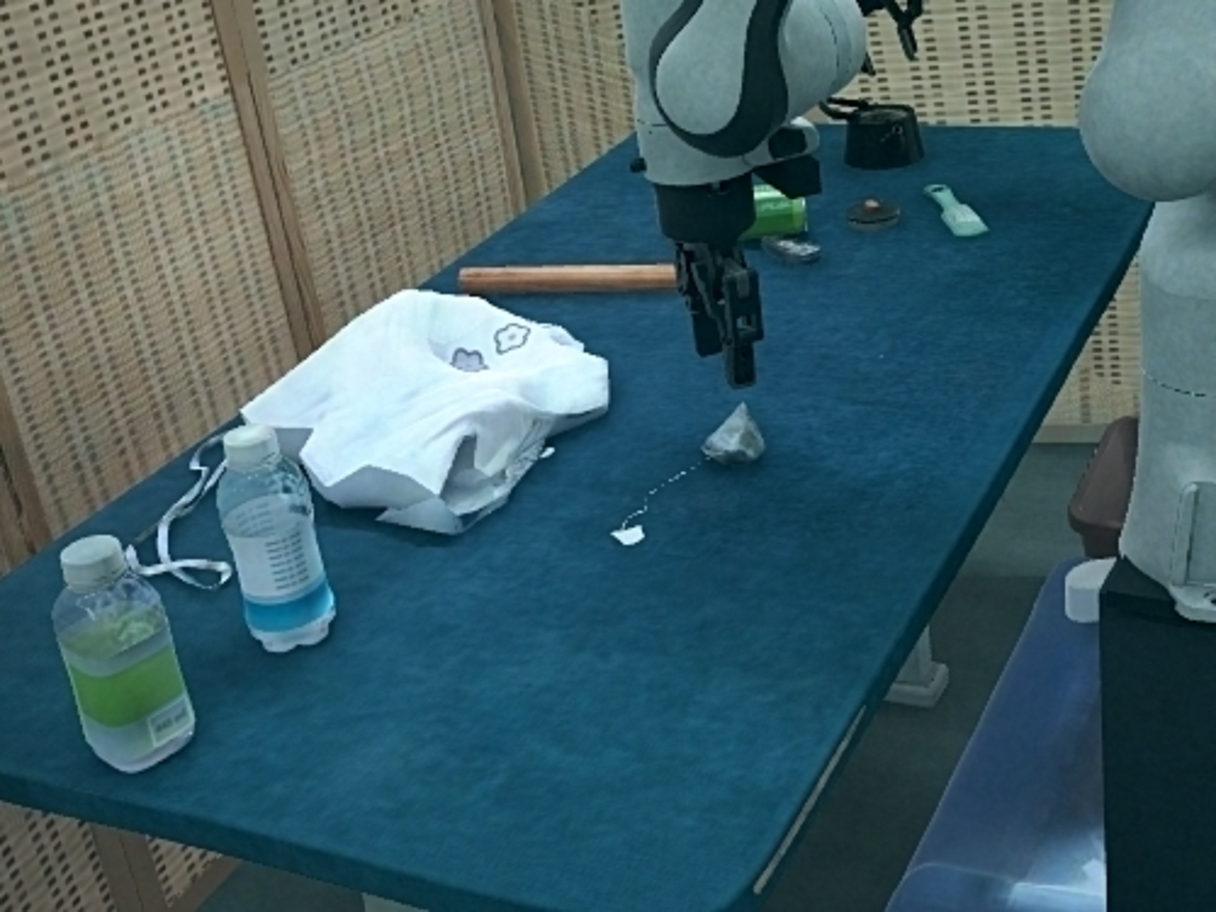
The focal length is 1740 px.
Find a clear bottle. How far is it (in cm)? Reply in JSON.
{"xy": [132, 716], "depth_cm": 108.3}
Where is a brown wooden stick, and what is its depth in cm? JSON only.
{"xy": [626, 273], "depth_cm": 175.3}
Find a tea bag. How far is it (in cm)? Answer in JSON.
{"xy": [742, 448], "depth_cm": 137.9}
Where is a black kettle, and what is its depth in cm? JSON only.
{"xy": [886, 139], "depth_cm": 201.6}
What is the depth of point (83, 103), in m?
1.833
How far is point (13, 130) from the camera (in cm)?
175.2
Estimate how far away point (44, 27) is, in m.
1.783
